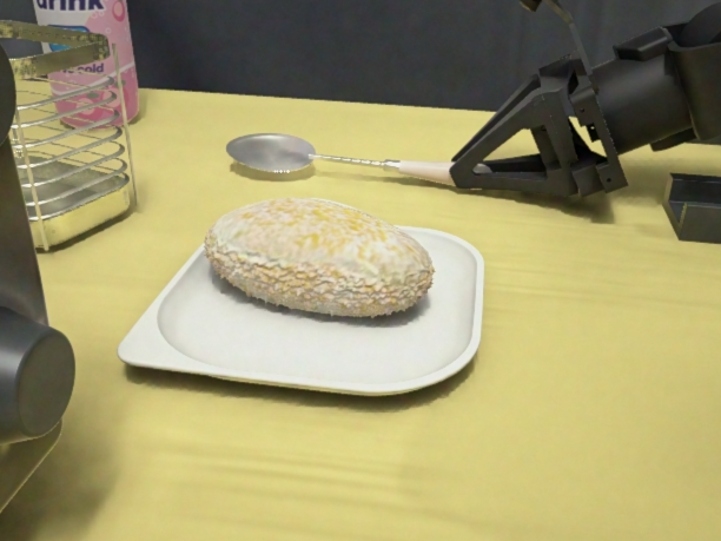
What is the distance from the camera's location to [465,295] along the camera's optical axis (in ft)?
1.123

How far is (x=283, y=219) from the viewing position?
32.5cm

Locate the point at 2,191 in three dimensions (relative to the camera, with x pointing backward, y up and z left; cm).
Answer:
(-18.8, 2.0, 9.2)

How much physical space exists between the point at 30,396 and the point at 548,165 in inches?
13.41

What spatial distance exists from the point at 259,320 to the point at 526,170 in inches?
9.26

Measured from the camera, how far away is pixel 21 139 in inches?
13.99

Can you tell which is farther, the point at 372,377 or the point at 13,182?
the point at 372,377

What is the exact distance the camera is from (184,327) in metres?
0.321

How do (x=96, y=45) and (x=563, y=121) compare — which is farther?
(x=563, y=121)

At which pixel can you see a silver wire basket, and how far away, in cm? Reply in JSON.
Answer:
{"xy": [67, 215], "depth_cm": 39.2}

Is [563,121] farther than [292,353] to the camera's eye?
Yes

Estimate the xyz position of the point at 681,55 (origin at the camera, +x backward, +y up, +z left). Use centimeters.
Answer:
(-38.5, 11.7, -17.6)

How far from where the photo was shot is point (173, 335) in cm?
31.2

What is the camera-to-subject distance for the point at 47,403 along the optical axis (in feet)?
0.618

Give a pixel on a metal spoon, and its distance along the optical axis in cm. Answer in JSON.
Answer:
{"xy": [252, 152], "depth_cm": 50.1}

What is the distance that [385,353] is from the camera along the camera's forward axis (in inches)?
12.08

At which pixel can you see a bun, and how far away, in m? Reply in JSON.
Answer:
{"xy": [344, 279], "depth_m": 0.310}

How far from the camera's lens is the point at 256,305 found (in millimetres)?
339

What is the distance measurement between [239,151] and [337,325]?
21.8 cm

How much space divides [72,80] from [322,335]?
35.6cm
